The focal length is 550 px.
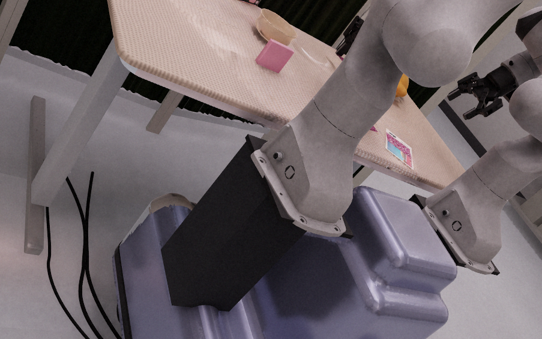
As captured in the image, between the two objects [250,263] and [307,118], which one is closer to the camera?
[307,118]

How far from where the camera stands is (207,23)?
129.6 centimetres

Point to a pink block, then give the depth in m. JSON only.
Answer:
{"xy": [273, 57], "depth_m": 1.299}

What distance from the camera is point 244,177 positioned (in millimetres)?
999

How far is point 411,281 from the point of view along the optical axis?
40.55 inches

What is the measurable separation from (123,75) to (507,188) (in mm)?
918

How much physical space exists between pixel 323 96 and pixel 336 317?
0.414 meters

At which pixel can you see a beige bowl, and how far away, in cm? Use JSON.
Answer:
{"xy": [275, 29], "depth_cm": 140.5}

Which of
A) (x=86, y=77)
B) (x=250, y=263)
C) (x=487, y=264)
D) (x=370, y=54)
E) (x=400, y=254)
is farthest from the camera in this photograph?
(x=86, y=77)

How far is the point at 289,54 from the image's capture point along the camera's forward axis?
4.291ft

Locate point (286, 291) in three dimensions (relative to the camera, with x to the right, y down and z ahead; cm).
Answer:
(3.2, 25.6, 114.7)

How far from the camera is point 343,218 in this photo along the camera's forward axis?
0.987 meters

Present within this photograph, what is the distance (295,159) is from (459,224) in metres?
0.502

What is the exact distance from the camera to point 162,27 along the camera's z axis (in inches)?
44.24

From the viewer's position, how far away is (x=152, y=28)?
1.090m

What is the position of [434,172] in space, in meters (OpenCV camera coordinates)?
(0.459, 0.008, 1.531)

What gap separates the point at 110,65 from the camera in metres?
1.287

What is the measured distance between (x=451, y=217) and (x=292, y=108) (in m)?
0.434

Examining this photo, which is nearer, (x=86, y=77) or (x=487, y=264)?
(x=487, y=264)
